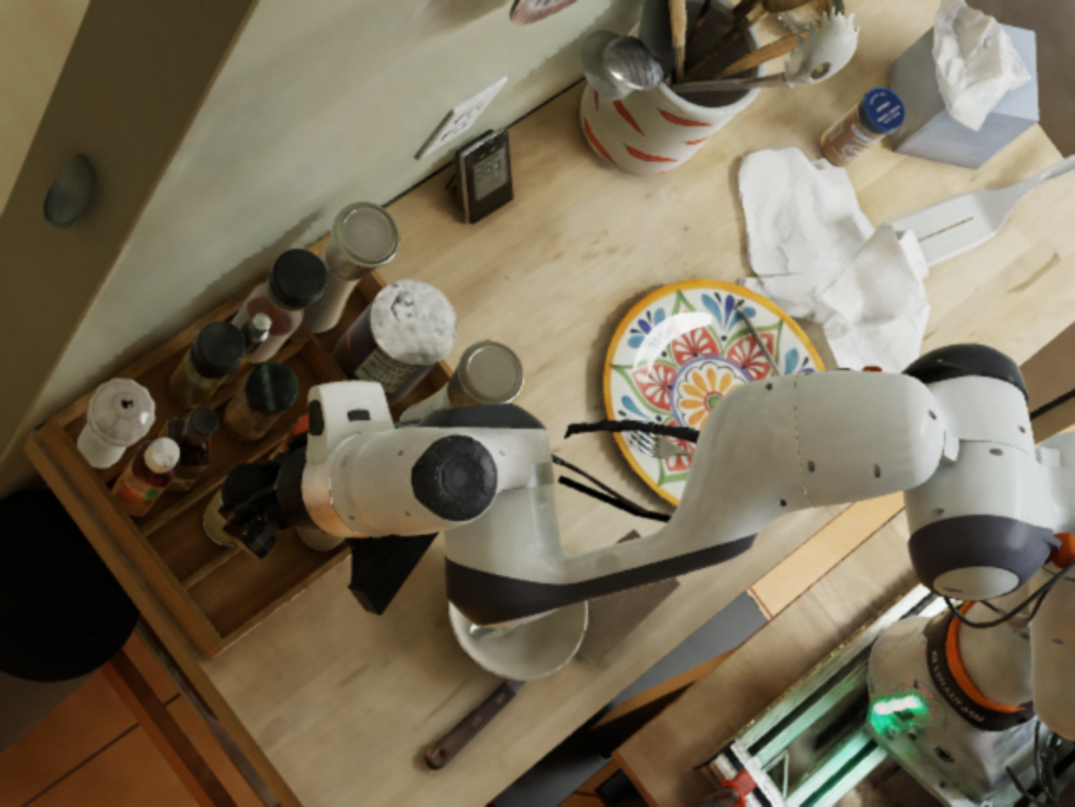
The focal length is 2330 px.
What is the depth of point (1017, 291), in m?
2.643
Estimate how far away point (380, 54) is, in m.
1.733
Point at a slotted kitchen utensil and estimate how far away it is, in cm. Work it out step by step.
Location: (951, 210)
Edge pixels: (978, 189), (995, 232)
Apparent span = sqrt((995 - 978)**2 + (232 - 189)**2) = 46 px
Actual span ~ 5.2 cm
Distance = focal length * actual span / apparent span = 2330 * 5.2 / 46 = 263.4 cm
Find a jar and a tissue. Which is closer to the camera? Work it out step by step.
Jar: at (185, 387), depth ~ 218.7 cm
Tissue: at (978, 84), depth ~ 251.9 cm
Depths: 218.7 < 251.9
Answer: jar
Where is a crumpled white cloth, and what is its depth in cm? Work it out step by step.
Location: (820, 253)
Edge pixels: (739, 182), (923, 333)
Apparent span = sqrt((923 - 739)**2 + (333 - 182)**2) = 238 px
Actual span ~ 25.8 cm
Distance = focal length * actual span / apparent span = 2330 * 25.8 / 238 = 252.6 cm
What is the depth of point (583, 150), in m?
2.493
